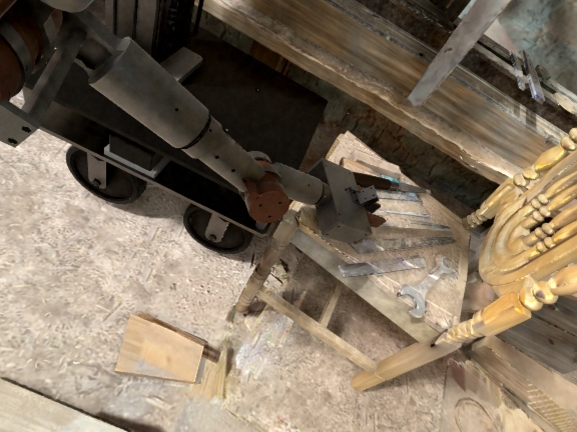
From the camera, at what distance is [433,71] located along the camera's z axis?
0.739m

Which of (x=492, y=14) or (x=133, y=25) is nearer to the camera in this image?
(x=492, y=14)

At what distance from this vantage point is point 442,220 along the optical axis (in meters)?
0.851

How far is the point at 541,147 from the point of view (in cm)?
92.9

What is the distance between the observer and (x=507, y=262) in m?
0.629

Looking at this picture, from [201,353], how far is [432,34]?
3.165ft

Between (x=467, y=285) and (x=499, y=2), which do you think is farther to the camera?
(x=467, y=285)

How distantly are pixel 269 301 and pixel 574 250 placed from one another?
61.2 cm

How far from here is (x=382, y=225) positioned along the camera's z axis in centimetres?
70.5

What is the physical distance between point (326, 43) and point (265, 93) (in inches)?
8.27

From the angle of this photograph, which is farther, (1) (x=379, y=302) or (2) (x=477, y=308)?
(2) (x=477, y=308)

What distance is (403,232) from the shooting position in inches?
30.00

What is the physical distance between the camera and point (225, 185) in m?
0.674

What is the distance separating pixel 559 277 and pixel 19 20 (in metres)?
0.639

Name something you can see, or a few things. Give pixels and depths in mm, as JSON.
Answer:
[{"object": "short flat metal bar", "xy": [381, 264], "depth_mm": 671}, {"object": "flat metal strip", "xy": [402, 197], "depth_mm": 823}, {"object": "light brown wood block", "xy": [183, 354], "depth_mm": 813}, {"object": "grey flat steel bar", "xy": [461, 47], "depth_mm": 685}]

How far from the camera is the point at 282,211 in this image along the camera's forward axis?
1.566 ft

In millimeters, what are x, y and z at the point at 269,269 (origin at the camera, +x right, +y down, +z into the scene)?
(-40, 122, 802)

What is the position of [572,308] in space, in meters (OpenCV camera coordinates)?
(1.000, 0.327, 1.157)
